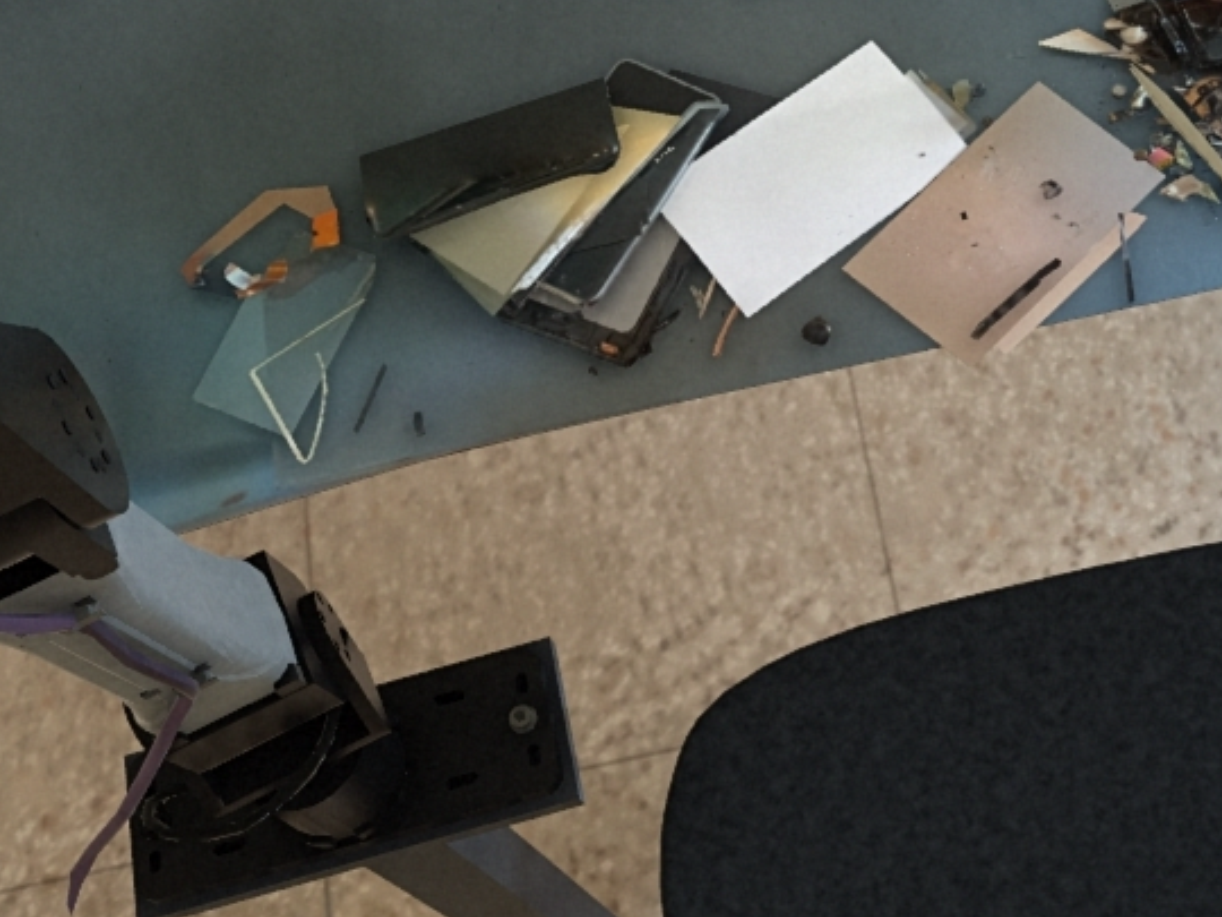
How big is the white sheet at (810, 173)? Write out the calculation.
Actual span ≈ 16.2 cm
Edges: (698, 255), (935, 83)
Span in the image = √((935 − 698)² + (255 − 83)²) = 293 px
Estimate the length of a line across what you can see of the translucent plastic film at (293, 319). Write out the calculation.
Actual span ≈ 10.7 cm
Edges: (240, 418), (334, 244)
Span in the image = √((334 − 240)² + (418 − 244)²) = 198 px
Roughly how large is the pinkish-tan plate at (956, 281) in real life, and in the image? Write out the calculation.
Actual span ≈ 15.0 cm
Edges: (912, 323), (1109, 133)
Span in the image = √((1109 − 912)² + (323 − 133)²) = 274 px
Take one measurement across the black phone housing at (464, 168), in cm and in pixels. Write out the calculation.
Actual span ≈ 13.9 cm
Edges: (364, 201), (615, 121)
Span in the image = √((615 − 364)² + (201 − 121)²) = 263 px
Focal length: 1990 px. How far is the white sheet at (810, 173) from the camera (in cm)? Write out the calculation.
Depth = focal length × actual span / span in the image = 1990 × 16.2 / 293 = 110.0 cm
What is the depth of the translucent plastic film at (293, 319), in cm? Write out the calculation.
Depth = focal length × actual span / span in the image = 1990 × 10.7 / 198 = 107.5 cm
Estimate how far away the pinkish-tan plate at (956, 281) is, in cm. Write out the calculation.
Depth = focal length × actual span / span in the image = 1990 × 15.0 / 274 = 108.9 cm
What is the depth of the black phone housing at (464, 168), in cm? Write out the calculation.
Depth = focal length × actual span / span in the image = 1990 × 13.9 / 263 = 105.2 cm
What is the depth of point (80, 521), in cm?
59.1
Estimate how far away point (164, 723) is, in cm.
76.2
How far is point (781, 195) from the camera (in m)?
1.056
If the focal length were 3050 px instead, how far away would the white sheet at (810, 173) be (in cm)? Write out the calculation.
Depth = focal length × actual span / span in the image = 3050 × 16.2 / 293 = 168.6 cm
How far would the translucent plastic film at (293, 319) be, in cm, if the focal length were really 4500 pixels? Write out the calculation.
Depth = focal length × actual span / span in the image = 4500 × 10.7 / 198 = 243.2 cm
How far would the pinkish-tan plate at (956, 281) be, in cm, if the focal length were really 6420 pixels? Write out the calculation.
Depth = focal length × actual span / span in the image = 6420 × 15.0 / 274 = 351.5 cm
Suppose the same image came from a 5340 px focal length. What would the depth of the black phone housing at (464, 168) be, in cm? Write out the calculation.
Depth = focal length × actual span / span in the image = 5340 × 13.9 / 263 = 282.2 cm
